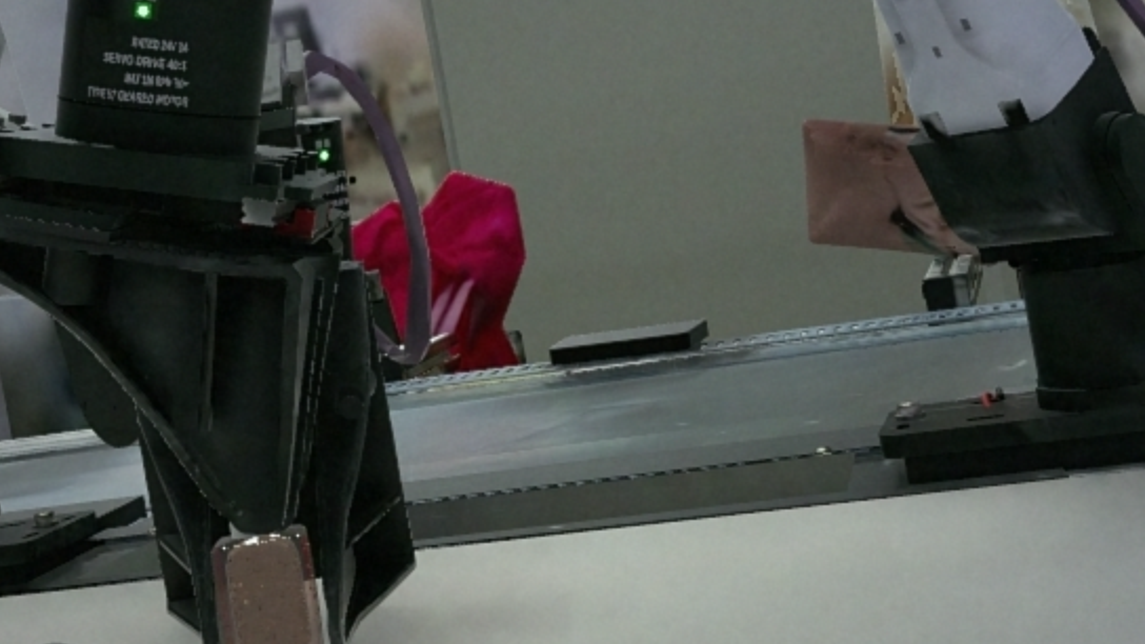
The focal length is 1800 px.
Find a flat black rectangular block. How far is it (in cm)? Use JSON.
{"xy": [678, 341], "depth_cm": 121.4}
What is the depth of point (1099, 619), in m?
0.53
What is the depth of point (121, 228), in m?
0.48
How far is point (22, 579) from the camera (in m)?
0.89
